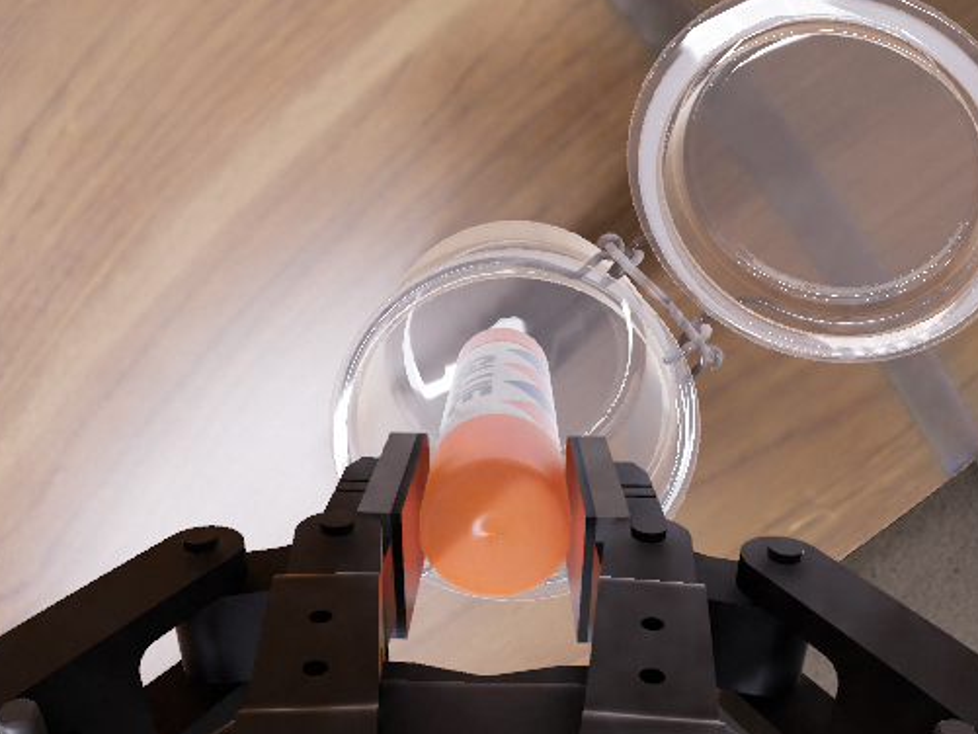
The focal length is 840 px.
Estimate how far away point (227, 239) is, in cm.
23.4
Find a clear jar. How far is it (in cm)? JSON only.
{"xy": [859, 184], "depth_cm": 15.0}
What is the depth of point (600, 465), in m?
0.138
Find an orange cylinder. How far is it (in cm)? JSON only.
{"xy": [502, 520], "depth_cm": 14.3}
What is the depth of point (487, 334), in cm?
22.7
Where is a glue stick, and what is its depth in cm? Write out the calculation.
Position in the image: (500, 377)
Edge pixels: (451, 388), (550, 388)
Apparent size = 550 - 451 = 99 px
True size ≈ 2.3 cm
Distance = focal length * true size / apparent size = 840 * 2.3 / 99 = 19.5 cm
